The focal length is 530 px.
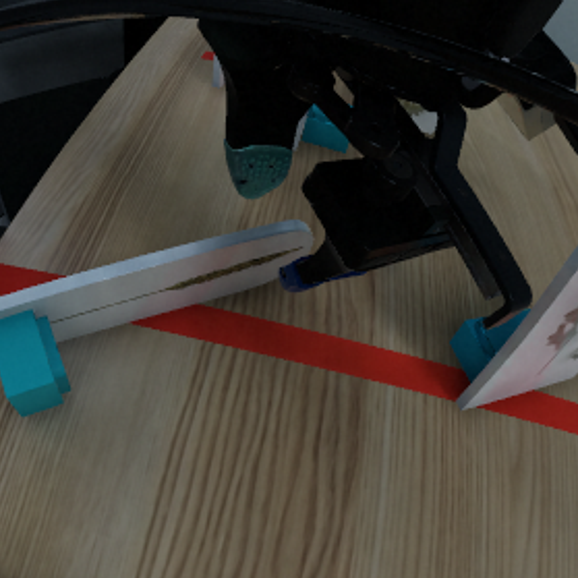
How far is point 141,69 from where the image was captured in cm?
40.0

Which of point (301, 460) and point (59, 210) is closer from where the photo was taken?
point (301, 460)

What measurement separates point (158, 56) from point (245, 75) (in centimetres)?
28.1

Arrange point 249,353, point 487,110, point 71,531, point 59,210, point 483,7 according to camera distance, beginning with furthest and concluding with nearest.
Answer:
1. point 487,110
2. point 59,210
3. point 249,353
4. point 71,531
5. point 483,7

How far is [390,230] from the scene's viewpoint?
0.137 m

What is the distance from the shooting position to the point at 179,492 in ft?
0.619

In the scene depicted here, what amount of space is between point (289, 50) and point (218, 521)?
0.565 ft

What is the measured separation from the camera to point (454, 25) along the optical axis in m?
0.111

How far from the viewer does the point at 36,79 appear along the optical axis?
5.848ft

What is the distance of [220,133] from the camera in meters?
0.351

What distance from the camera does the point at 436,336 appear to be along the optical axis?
26.9cm

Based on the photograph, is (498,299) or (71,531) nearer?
(71,531)

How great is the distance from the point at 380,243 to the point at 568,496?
185mm

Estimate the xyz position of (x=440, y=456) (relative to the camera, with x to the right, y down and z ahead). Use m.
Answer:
(0.070, 0.072, 0.224)

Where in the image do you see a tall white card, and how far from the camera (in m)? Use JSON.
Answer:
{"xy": [249, 264], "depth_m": 0.234}

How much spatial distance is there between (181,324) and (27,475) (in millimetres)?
98

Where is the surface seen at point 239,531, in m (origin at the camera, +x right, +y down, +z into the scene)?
(-0.017, 0.091, 0.184)

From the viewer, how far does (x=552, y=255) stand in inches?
13.54
